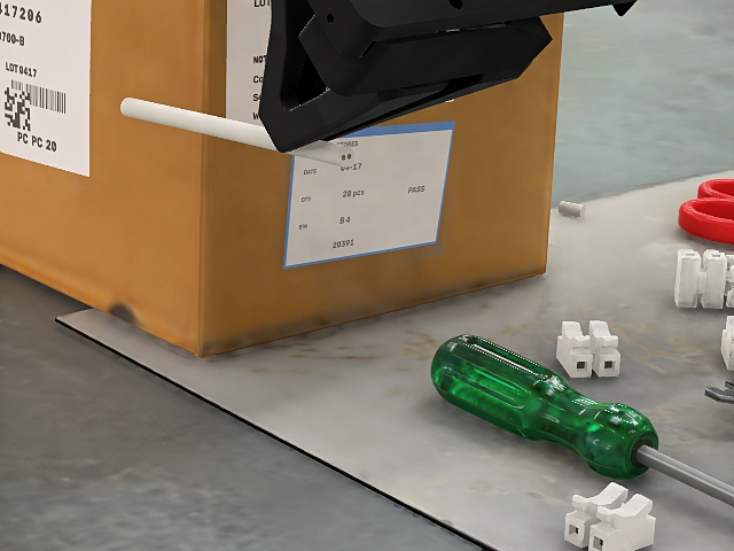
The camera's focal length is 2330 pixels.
(1) Who is nearer to the camera, the surface at x=598, y=192 or the green handled screwdriver seen at x=473, y=361? Answer in a sentence.
Solution: Between the green handled screwdriver seen at x=473, y=361 and the surface at x=598, y=192, the nearer to the camera turns out to be the green handled screwdriver seen at x=473, y=361.
(2) Who is nearer to the camera, the white terminal block seen at x=576, y=357 or the connector seen at x=633, y=526? Answer in a sentence.
Solution: Between the connector seen at x=633, y=526 and the white terminal block seen at x=576, y=357, the nearer to the camera turns out to be the connector.
(3) Who is nearer to the camera, the surface at x=526, y=21 or the surface at x=514, y=484? Answer in a sentence.
Solution: Between the surface at x=514, y=484 and the surface at x=526, y=21, the nearer to the camera turns out to be the surface at x=526, y=21.
(4) Who is nearer to the camera, the surface at x=607, y=397 or the surface at x=707, y=52? Answer in a sentence.
Solution: Between the surface at x=707, y=52 and the surface at x=607, y=397, the nearer to the camera turns out to be the surface at x=607, y=397.
(5) Guess how far the surface at x=164, y=262 is from the lens. (Unit: inches) Answer in a sentence.
Solution: Looking through the camera, the surface at x=164, y=262 is about 31.2in away.
(6) how far between the green handled screwdriver seen at x=473, y=361 and the connector seen at x=633, y=526
(Unit: inches) Answer in a sentence.
Solution: The straight-line distance between the green handled screwdriver seen at x=473, y=361 and the connector seen at x=633, y=526 is 4.2in.
